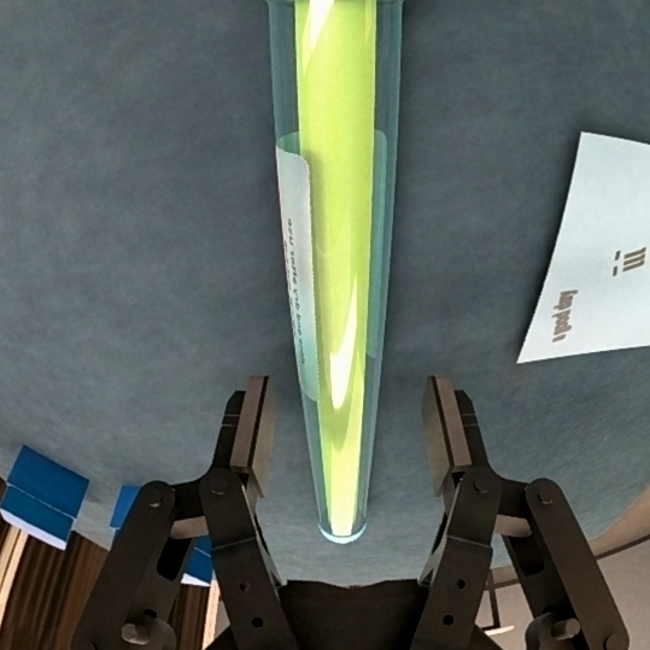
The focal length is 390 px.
Is the white picture card near [619, 241] or is the spot at pixel [16, 18] the farther one from the camera?
Options: the spot at pixel [16, 18] | the white picture card near [619, 241]
the white picture card near [619, 241]
Is the long yellow-green toy near [343, 290] or is the spot at pixel [105, 516] the farther one from the camera?
Options: the spot at pixel [105, 516] | the long yellow-green toy near [343, 290]
the spot at pixel [105, 516]
Is the spot at pixel [613, 474] or is the spot at pixel [51, 164] the farther one from the camera?
Options: the spot at pixel [51, 164] | the spot at pixel [613, 474]
the spot at pixel [613, 474]
Is the spot at pixel [270, 393] or is the spot at pixel [157, 405] the farther one from the camera?
Options: the spot at pixel [270, 393] | the spot at pixel [157, 405]
the spot at pixel [157, 405]
Distance of the spot at pixel [204, 162] from the lens?
Options: 102 millimetres | 155 millimetres | 235 millimetres | 67 millimetres
102 millimetres
What is the distance between the spot at pixel [157, 405] and the long yellow-green toy near [343, 290], measured point to point?
Options: 29 millimetres | 14 millimetres | 134 millimetres | 63 millimetres
134 millimetres
